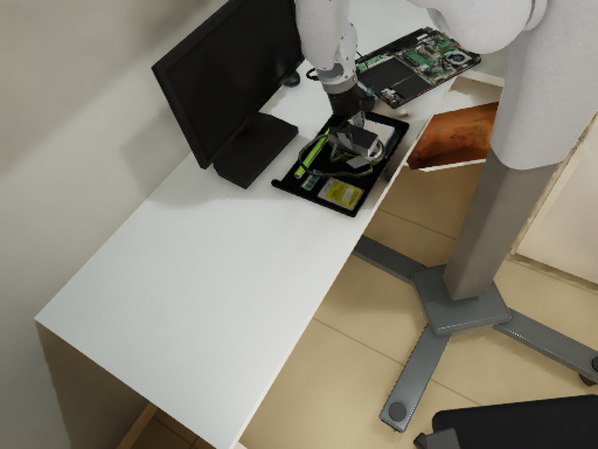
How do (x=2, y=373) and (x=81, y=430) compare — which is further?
(x=81, y=430)

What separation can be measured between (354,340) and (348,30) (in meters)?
1.151

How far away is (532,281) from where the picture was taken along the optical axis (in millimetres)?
1717

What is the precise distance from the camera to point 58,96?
81.6 centimetres

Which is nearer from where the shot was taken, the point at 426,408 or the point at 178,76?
the point at 178,76

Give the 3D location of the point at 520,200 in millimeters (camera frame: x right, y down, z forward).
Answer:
(530, -57, 1044)

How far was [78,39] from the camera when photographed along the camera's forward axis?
0.808m

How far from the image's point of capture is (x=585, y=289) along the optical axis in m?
1.677

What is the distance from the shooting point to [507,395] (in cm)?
148.9

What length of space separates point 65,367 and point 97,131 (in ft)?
2.001

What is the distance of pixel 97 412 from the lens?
128.7 centimetres

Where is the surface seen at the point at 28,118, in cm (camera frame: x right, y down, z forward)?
(-48.5, -19.0, 78.2)

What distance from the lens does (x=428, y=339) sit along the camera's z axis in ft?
4.912

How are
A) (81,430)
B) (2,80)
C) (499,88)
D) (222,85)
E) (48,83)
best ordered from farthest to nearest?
(499,88) > (81,430) > (222,85) > (48,83) > (2,80)

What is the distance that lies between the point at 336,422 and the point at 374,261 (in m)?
0.594

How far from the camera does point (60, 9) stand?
29.86 inches

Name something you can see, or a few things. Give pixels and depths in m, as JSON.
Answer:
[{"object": "black monitor", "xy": [210, 75], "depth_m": 0.902}, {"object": "hard disk", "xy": [340, 192], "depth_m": 1.063}]

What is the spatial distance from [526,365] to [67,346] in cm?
146.4
